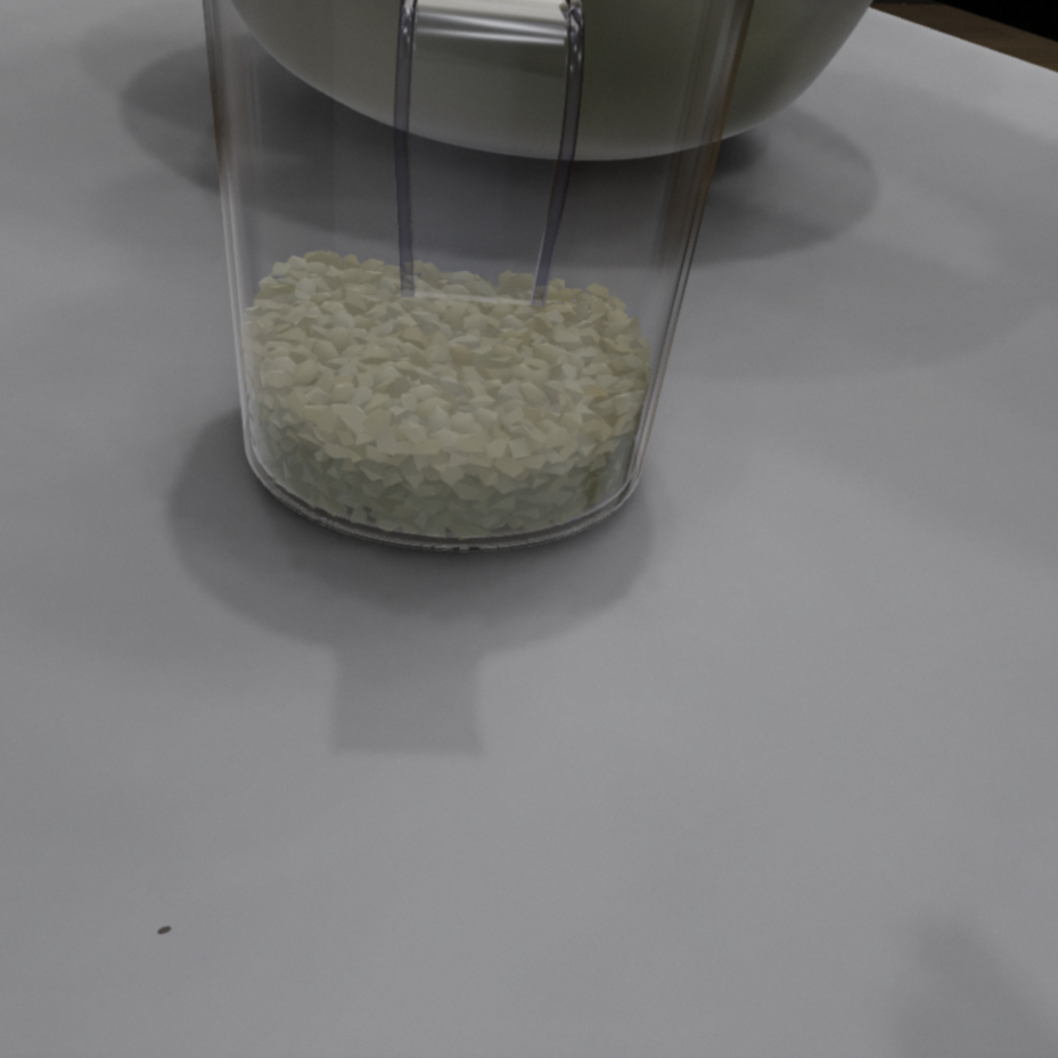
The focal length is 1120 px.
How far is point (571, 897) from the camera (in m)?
0.115
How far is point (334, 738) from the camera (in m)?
0.129
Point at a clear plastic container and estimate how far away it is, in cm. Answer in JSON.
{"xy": [432, 195], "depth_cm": 10.6}
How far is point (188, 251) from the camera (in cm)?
23.5
